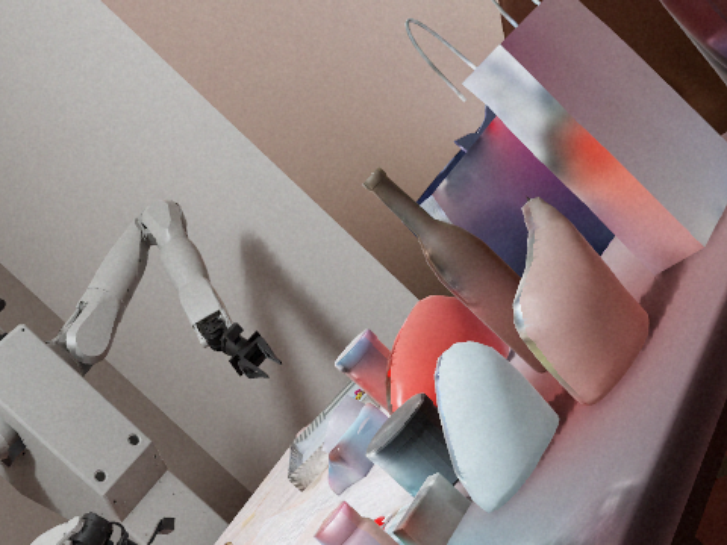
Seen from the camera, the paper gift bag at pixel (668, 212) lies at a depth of 42 inches.
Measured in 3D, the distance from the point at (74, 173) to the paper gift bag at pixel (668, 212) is 105 inches.
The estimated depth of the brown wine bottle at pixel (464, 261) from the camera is 46 inches.
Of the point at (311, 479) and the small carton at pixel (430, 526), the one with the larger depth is the point at (311, 479).
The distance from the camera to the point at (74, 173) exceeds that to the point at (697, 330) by 96 inches.
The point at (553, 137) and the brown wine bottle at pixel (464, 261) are 7 inches apart.
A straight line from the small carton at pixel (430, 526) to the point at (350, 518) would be 4 inches long.
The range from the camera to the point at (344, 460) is 60 inches.
